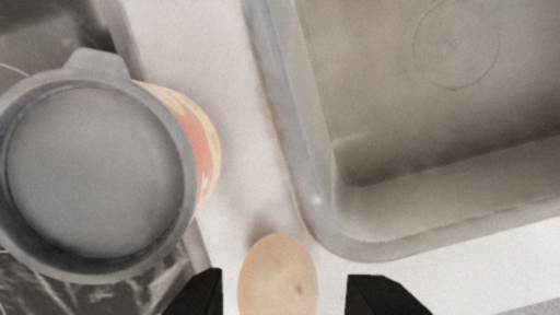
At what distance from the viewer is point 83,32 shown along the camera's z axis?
0.138 metres

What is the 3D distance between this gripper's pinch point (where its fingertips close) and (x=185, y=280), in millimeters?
61

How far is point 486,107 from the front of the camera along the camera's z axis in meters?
0.212

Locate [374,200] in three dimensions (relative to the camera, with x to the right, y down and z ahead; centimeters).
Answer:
(5.9, 2.7, 19.7)

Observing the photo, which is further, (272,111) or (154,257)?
(272,111)

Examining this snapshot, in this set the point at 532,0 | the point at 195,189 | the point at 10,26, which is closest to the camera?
the point at 195,189

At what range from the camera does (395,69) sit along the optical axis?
8.18 inches

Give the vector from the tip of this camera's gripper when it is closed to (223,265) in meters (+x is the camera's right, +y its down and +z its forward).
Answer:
(-0.031, 0.001, 0.038)

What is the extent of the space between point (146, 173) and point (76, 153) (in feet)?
0.072

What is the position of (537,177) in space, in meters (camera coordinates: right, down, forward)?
(0.139, 0.011, 0.169)

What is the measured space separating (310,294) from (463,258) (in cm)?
8.6

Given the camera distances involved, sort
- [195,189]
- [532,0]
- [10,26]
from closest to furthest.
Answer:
[195,189] < [10,26] < [532,0]

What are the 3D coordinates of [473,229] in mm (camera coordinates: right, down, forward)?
(93, 35, 152)

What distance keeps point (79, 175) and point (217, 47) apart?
0.080 metres

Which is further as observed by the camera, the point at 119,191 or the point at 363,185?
the point at 363,185

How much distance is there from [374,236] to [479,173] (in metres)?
0.089

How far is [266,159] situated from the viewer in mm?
152

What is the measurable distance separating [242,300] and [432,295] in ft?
0.330

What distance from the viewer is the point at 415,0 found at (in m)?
0.201

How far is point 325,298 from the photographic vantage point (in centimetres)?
16.3

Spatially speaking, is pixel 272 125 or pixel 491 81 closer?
pixel 272 125

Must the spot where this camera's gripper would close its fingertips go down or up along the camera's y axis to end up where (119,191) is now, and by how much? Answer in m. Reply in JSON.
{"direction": "up", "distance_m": 0.043}

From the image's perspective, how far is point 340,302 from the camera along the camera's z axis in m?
0.163

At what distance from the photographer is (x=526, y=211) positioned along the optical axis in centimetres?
15.1

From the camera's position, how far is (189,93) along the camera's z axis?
0.147 metres

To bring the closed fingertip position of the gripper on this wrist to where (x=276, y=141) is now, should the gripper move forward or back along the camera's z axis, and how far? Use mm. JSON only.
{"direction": "forward", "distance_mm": 29}

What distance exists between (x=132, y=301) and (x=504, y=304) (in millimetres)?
192
